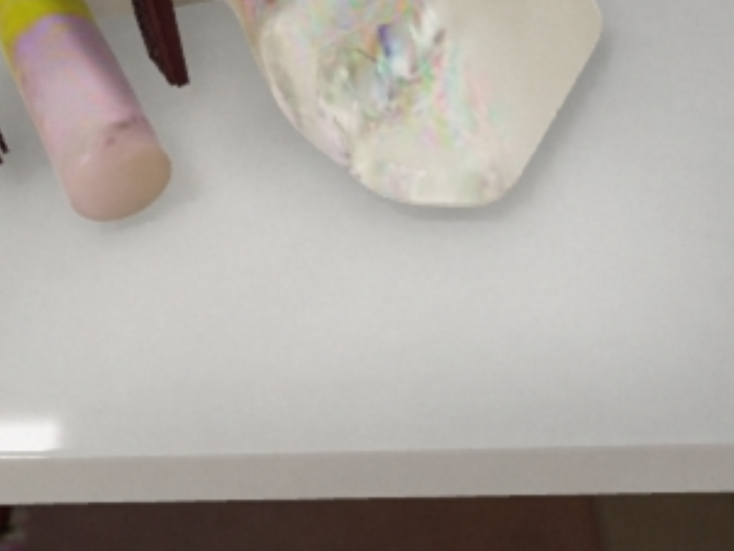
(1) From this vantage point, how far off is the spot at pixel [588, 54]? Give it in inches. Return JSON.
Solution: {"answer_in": 13.2}
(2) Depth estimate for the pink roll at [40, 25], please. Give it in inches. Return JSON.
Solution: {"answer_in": 12.6}
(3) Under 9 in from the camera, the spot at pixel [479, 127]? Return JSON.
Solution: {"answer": false}
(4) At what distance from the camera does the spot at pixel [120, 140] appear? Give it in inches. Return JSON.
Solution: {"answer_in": 11.6}
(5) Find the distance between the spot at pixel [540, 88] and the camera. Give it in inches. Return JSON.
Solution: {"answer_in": 12.6}
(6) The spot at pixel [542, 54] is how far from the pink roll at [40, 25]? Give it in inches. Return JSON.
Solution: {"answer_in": 5.9}
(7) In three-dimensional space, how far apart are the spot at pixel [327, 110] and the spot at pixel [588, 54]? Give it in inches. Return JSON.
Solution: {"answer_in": 3.3}
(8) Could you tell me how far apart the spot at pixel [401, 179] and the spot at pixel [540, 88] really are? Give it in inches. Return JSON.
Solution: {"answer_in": 2.1}
